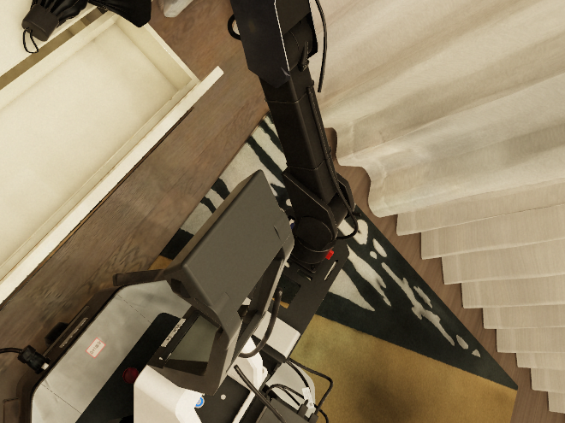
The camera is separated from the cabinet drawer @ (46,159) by 0.82 m.
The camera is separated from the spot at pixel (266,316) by 0.83 m.
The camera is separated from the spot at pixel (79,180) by 0.84 m.
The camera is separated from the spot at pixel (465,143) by 1.47 m.
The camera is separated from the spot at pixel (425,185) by 1.57 m.
